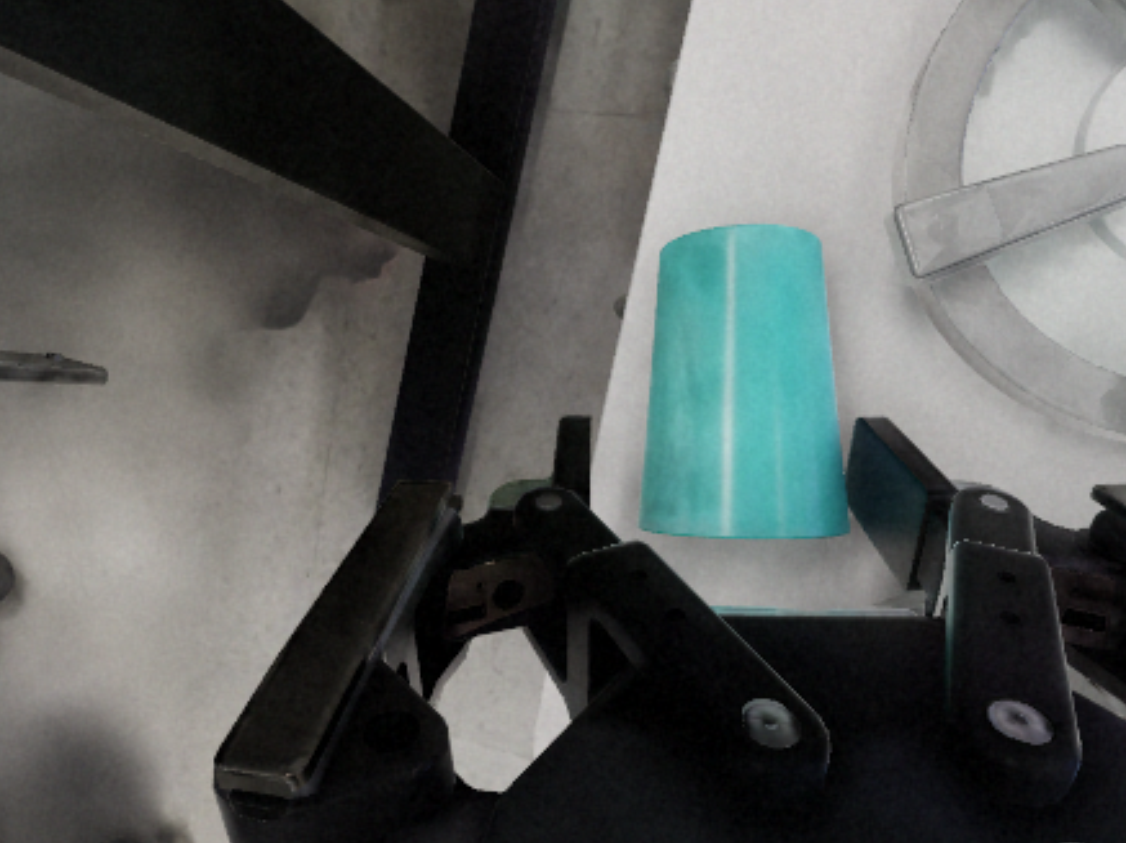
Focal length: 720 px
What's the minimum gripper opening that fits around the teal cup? 41 millimetres
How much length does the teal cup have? 67 millimetres
